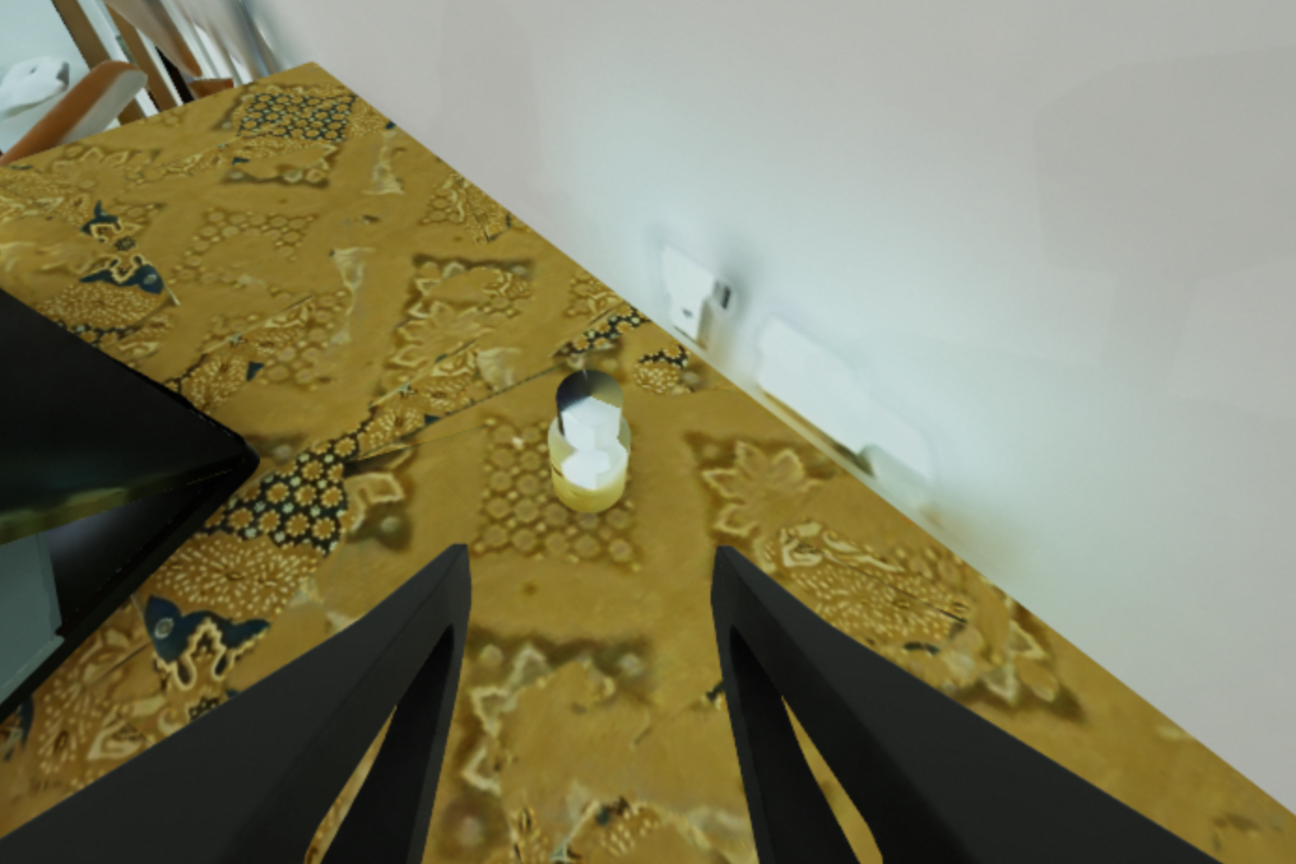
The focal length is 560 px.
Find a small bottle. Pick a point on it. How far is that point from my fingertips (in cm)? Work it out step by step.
Where the fingertips would meet: pixel (591, 578), depth ~ 11.3 cm
Small bottle: pixel (582, 485), depth ~ 21.9 cm
Forward = object depth - fingertip depth = 21.9 - 11.3 = 10.6 cm
Right of the fingertips ~ -0.5 cm
Down from the fingertips ~ 0.4 cm
Total distance = sqrt(forward**2 + right**2 + down**2) = sqrt(10.6**2 + (-0.5)**2 + 0.4**2) = 10.6 cm
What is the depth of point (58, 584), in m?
0.213
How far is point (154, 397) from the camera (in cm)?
24.8
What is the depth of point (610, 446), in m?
0.209
